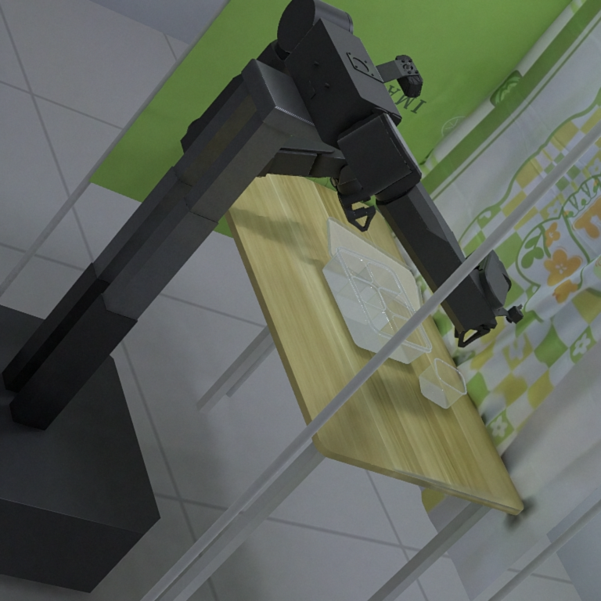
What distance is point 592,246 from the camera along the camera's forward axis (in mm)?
3669

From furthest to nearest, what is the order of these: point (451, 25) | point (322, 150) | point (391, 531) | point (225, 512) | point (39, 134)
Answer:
1. point (39, 134)
2. point (391, 531)
3. point (451, 25)
4. point (322, 150)
5. point (225, 512)

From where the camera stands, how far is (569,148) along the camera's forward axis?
377.9 cm

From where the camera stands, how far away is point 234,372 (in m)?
4.375

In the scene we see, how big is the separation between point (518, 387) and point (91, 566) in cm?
101.6

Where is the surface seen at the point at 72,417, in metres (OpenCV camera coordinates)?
(-0.498, 0.255, 3.621)

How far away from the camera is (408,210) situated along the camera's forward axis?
306.8cm

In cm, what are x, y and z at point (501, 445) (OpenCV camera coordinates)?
(44.4, 32.1, 366.6)

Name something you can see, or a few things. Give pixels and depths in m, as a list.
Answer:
- clear container [443, 376]: 3.694 m
- clear storage box [345, 289]: 3.663 m

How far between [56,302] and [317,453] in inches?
52.60

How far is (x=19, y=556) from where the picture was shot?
342.2cm

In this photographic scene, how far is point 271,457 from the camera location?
4.520 m

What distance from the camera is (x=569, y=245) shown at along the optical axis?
3.698m

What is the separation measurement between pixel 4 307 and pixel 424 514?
161.8 cm

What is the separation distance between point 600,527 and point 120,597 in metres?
1.928

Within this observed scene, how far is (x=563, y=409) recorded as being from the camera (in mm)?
3574

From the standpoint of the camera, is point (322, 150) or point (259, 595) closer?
point (322, 150)

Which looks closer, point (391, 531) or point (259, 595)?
point (259, 595)
